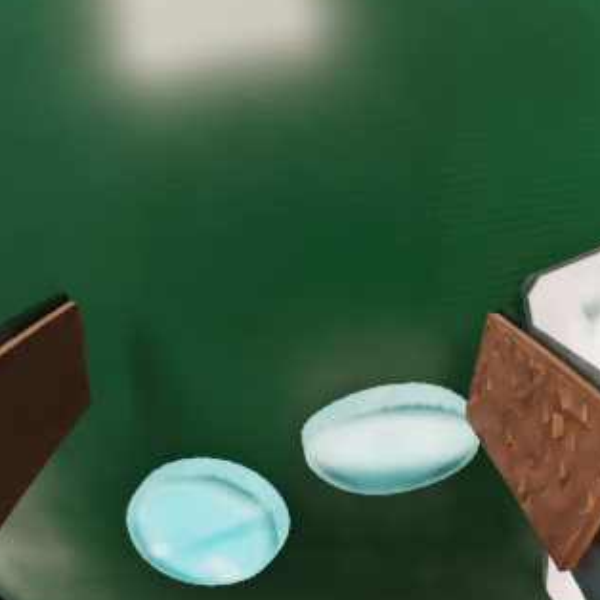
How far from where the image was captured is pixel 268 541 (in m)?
0.133

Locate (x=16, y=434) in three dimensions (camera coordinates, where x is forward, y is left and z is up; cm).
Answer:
(5.6, 4.5, -2.1)

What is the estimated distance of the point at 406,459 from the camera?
0.124 metres

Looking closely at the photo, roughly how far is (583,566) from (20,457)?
89 millimetres

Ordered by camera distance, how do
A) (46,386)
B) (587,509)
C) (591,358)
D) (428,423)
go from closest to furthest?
1. (587,509)
2. (46,386)
3. (591,358)
4. (428,423)

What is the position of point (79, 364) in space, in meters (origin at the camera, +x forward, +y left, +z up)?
(0.082, 0.046, -0.013)

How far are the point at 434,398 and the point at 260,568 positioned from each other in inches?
3.55

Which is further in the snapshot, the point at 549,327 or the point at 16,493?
the point at 549,327

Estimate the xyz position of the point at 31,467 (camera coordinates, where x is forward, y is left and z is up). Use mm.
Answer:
(60, 46, -28)

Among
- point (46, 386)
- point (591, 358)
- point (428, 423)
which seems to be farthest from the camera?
point (428, 423)

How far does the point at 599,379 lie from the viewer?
0.172 ft

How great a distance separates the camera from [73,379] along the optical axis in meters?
0.079

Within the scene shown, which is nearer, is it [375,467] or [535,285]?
[535,285]

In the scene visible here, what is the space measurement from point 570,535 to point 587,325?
5.8cm

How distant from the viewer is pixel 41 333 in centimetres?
6.6

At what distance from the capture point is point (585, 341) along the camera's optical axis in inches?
3.52

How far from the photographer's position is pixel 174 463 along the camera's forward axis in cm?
12.6

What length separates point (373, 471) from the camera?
0.124 m

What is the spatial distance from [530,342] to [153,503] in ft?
0.404

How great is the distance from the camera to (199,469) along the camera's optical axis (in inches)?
4.88

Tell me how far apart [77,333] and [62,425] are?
0.064 ft

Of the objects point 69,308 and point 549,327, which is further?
point 549,327

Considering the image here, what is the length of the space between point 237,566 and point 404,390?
9.1 centimetres
